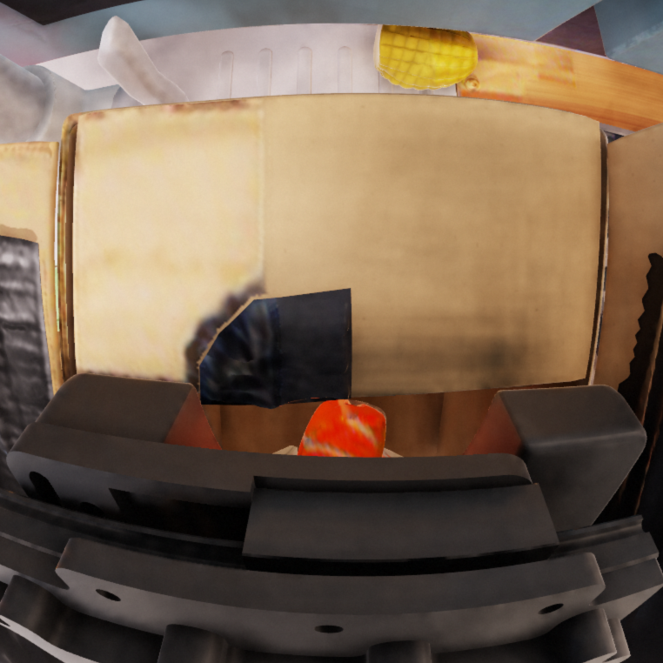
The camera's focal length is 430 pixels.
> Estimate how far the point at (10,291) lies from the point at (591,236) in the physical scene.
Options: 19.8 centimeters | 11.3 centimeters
11.3 centimeters
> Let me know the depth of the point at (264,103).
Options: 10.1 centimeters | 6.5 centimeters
6.5 centimeters
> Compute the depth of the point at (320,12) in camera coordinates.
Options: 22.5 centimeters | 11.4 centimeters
11.4 centimeters
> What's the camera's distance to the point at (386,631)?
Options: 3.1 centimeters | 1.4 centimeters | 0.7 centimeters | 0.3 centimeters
3.1 centimeters
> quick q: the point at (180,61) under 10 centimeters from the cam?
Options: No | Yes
No
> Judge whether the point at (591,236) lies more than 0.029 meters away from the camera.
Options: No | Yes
Yes
